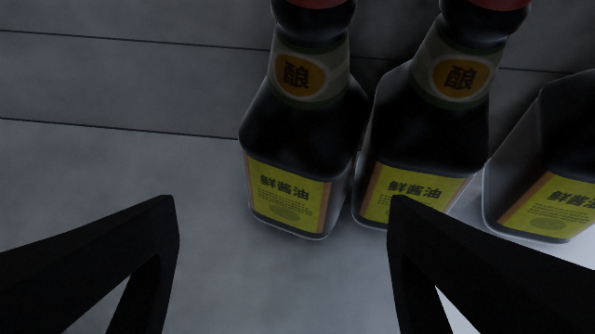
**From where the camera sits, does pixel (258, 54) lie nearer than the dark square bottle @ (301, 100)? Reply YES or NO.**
NO

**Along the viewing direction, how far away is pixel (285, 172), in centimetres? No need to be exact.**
24 cm

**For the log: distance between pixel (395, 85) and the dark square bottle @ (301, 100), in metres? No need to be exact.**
0.06 m

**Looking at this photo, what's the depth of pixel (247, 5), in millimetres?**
233 mm

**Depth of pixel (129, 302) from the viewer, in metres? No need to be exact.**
0.09 m

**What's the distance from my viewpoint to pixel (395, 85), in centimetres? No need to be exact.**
23 cm

